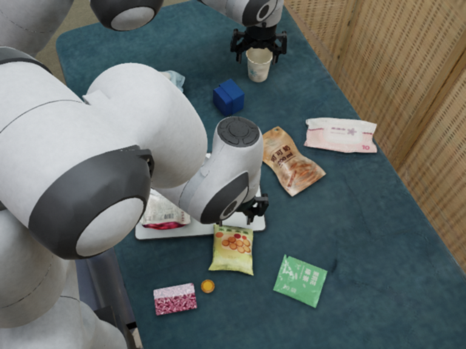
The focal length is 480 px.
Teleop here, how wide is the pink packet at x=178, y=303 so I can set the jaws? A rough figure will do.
The pink packet at x=178, y=303 is approximately 6cm in width.
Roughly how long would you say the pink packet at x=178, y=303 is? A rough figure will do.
The object referred to as the pink packet at x=178, y=303 is roughly 9cm long.
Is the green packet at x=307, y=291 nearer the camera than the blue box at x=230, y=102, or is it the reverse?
In the depth comparison of the green packet at x=307, y=291 and the blue box at x=230, y=102, the closer one is the green packet.
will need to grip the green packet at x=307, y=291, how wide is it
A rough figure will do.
Measured across, the green packet at x=307, y=291 comes to 10cm.
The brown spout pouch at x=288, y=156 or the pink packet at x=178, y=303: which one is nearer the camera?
The nearer to the camera, of the brown spout pouch at x=288, y=156 and the pink packet at x=178, y=303, is the pink packet.
